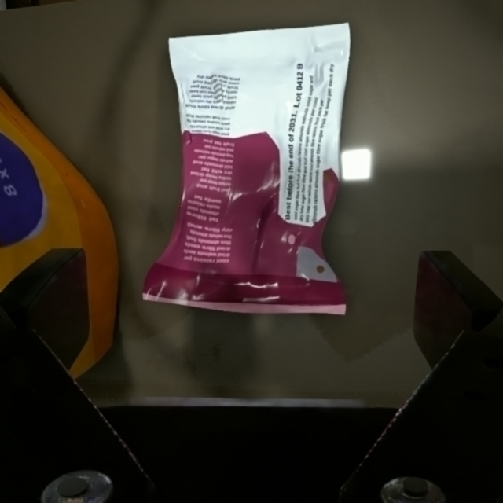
How far from the tips of my gripper is the point at (30,40)? Roughly is fine. Write numbers in words.
=> nineteen centimetres
Test item: indicate whether the point at (32,158) is located left or right of the gripper.
=> left
How much up or down, in tool terms, separates the jaws' aim from the point at (451,25)? Roughly is fine. Write numbers in words.
=> up by seven centimetres
The point at (451,25): left or right of the hand?
=> right
How far ahead along the tool axis is the point at (451,25) from the TCP? Roughly is fine. Write numbers in words.
=> eleven centimetres
